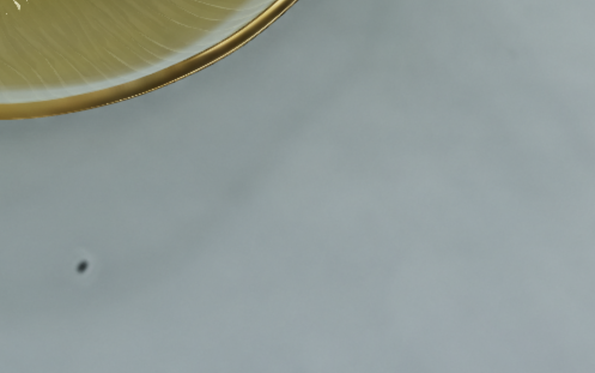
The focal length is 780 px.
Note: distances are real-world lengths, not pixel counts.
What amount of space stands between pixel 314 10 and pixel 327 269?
0.236 ft

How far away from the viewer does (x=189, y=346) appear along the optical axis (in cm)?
19.8

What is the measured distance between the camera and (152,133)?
206 mm

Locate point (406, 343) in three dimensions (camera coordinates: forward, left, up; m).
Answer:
(0.206, -0.029, -0.041)

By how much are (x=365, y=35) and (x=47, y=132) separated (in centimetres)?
9.0

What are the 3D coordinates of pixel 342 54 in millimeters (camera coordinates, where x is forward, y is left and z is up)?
(218, -13, 37)

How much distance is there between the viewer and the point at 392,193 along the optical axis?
0.697ft

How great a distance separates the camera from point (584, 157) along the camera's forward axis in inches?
8.78

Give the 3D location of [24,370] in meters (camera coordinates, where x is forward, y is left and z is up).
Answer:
(0.191, 0.067, -0.045)

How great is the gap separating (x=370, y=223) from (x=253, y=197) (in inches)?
1.27

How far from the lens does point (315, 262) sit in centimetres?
20.6

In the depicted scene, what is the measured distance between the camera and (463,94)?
0.221 metres

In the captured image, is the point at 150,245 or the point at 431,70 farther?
the point at 431,70

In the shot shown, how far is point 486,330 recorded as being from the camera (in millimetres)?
210

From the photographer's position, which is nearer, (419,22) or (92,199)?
(92,199)

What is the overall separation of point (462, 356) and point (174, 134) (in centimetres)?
9.6

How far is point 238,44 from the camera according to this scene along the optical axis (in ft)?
0.557

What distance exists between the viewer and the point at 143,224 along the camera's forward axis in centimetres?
20.1

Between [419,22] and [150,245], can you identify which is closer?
[150,245]

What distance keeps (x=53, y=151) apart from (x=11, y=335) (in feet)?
0.154

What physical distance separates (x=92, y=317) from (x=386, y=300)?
0.076m
